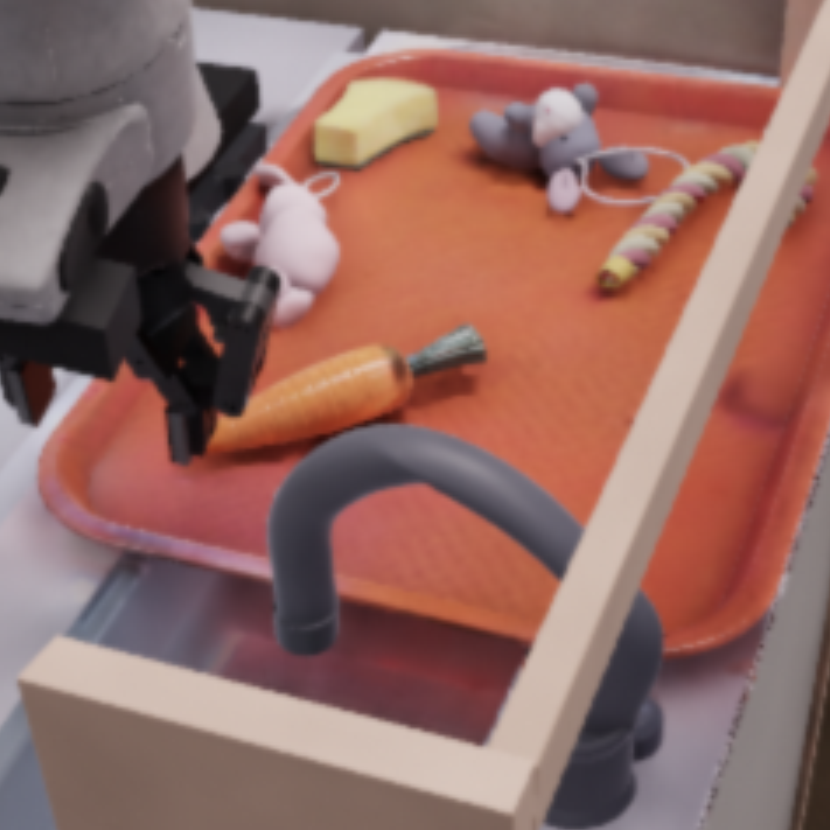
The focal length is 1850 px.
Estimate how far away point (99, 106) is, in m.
0.526
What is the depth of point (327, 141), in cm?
93.6
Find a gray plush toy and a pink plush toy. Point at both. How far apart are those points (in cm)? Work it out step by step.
Gray plush toy: at (544, 138), depth ≈ 89.8 cm
Pink plush toy: at (285, 250), depth ≈ 84.9 cm
Offset in the image plane ≈ 14.2 cm
Depth offset = 89.8 - 84.9 = 4.9 cm
Distance = sqrt(offset in the image plane^2 + depth offset^2) = sqrt(14.2^2 + 4.9^2) = 15.0 cm
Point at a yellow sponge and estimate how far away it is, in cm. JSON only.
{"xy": [393, 99], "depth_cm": 94.2}
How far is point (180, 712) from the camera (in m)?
0.310
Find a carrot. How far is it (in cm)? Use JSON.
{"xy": [330, 397], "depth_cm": 76.8}
